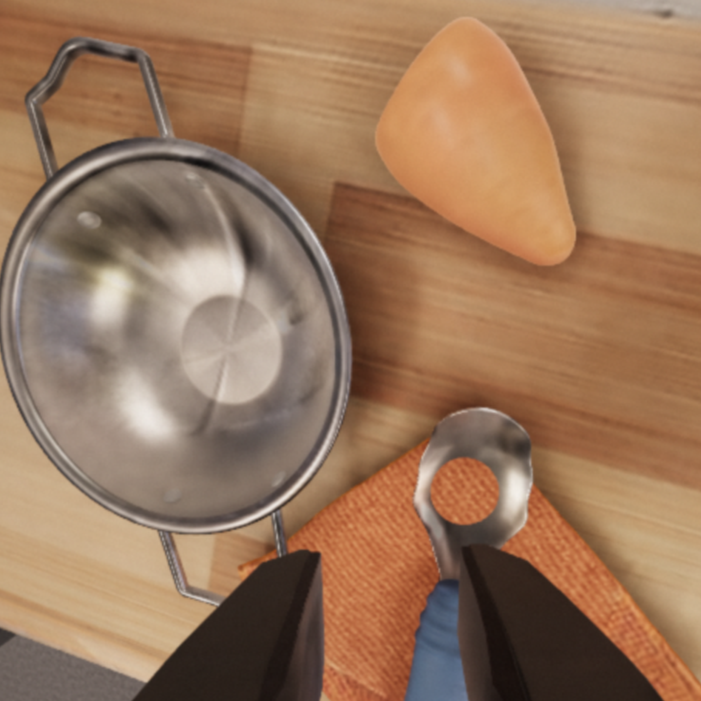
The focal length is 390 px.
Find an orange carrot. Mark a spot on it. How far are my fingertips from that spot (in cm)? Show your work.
Where the fingertips would meet: at (392, 594), depth ≈ 8.0 cm
Orange carrot: at (507, 173), depth ≈ 7.9 cm
Ahead = object depth - fingertip depth = 7.9 - 8.0 = -0.1 cm
Right of the fingertips ≈ 2.3 cm
Down from the fingertips ≈ -8.6 cm
Total distance = √(ahead² + right² + down²) = √((-0.1)² + 2.3² + (-8.6)²) = 8.9 cm
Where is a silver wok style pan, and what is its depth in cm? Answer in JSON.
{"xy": [170, 352], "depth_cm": 12.6}
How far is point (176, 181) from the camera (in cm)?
9.8
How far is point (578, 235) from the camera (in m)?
0.102
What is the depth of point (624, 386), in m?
0.107
